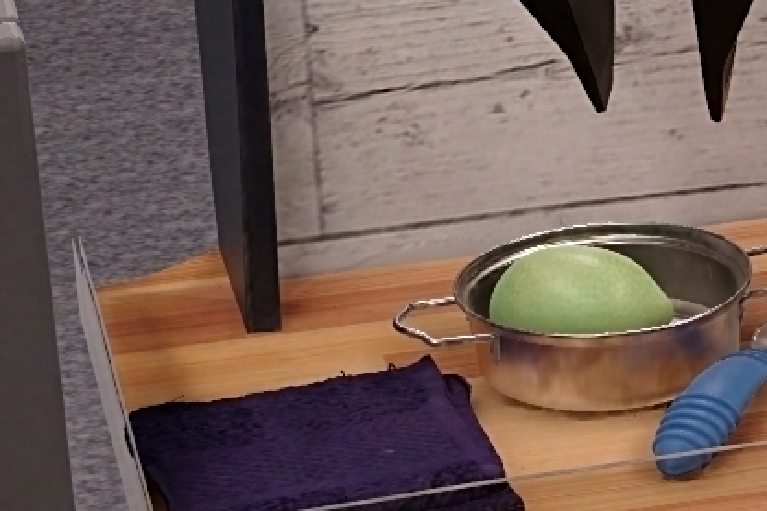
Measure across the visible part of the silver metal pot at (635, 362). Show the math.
Actual size: about 11.6 cm
Edges: (396, 316), (744, 316)
Size in the image = 744 - 396 = 348 px
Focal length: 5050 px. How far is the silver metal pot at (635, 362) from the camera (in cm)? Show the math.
Depth = focal length * actual size / size in the image = 5050 * 11.6 / 348 = 168.3 cm
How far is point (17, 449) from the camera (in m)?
1.361
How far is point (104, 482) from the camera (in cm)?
312.3
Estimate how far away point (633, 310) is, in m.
1.665
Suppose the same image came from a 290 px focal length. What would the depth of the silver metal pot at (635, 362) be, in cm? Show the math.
Depth = focal length * actual size / size in the image = 290 * 11.6 / 348 = 9.7 cm
